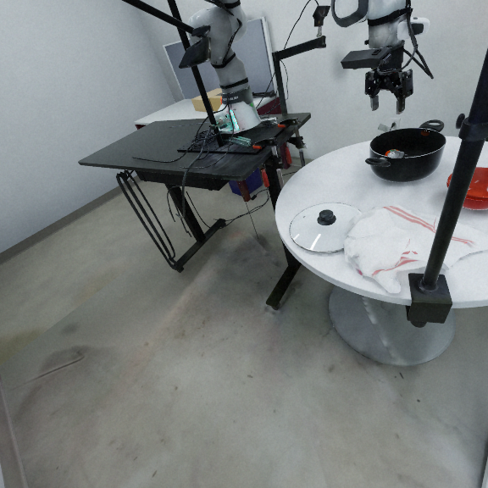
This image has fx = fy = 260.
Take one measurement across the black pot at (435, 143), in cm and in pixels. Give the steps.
Actual span ≈ 25.6 cm
Edges: (369, 164), (445, 144)
Apparent span = √((445 − 369)² + (164 − 144)²) = 79 px
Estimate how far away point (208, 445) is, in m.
1.097
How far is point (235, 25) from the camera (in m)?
0.891
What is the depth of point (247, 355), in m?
1.351
